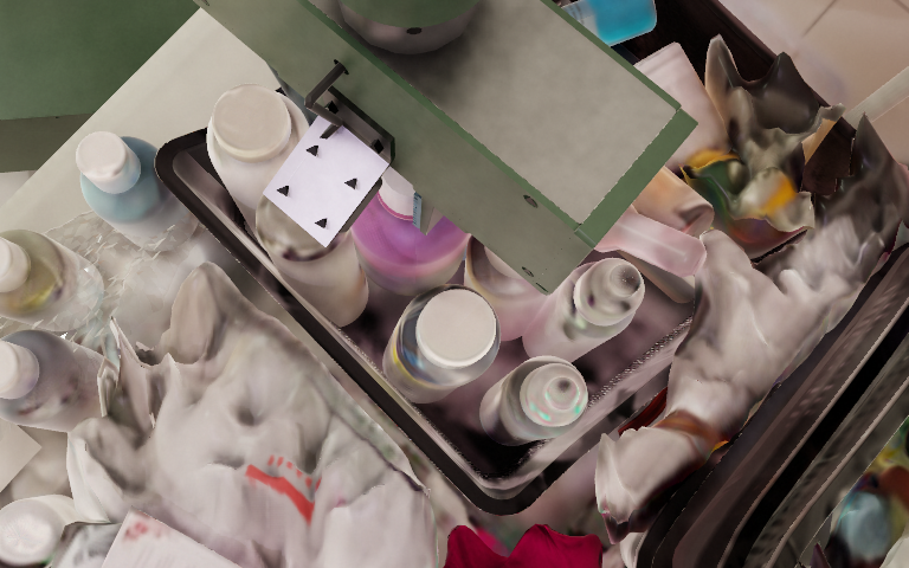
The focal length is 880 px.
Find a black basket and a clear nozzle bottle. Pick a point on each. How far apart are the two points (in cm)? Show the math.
Black basket: pixel (758, 476), depth ≈ 49.9 cm
Clear nozzle bottle: pixel (526, 418), depth ≈ 47.5 cm
Offset in the image plane ≈ 13.9 cm
Depth offset = 49.9 - 47.5 = 2.4 cm
Total distance = sqrt(offset in the image plane^2 + depth offset^2) = sqrt(13.9^2 + 2.4^2) = 14.1 cm
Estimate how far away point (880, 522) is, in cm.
38.4
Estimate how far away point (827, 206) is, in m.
0.518
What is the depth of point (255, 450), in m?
0.505
